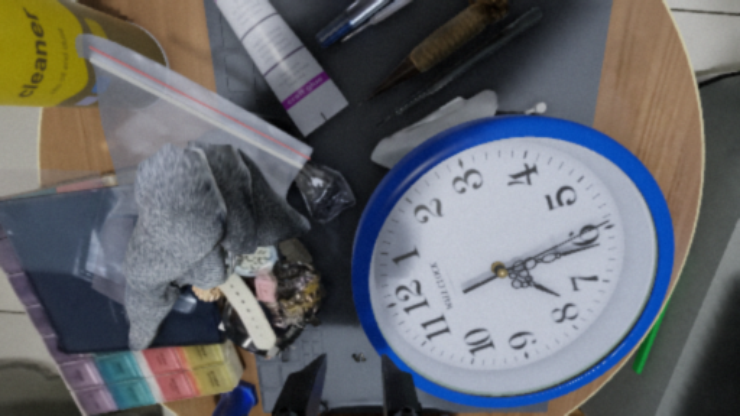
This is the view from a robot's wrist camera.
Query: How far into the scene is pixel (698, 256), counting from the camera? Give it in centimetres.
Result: 34.7
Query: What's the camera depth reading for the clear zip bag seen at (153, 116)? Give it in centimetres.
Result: 20.0
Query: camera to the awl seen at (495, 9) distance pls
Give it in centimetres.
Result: 23.0
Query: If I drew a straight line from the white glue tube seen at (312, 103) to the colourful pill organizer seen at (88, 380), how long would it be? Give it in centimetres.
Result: 32.8
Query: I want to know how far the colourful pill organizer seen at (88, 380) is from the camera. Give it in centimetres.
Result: 30.5
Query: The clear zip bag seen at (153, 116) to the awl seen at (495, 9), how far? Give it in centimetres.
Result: 23.5
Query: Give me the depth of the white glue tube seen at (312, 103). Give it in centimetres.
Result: 25.6
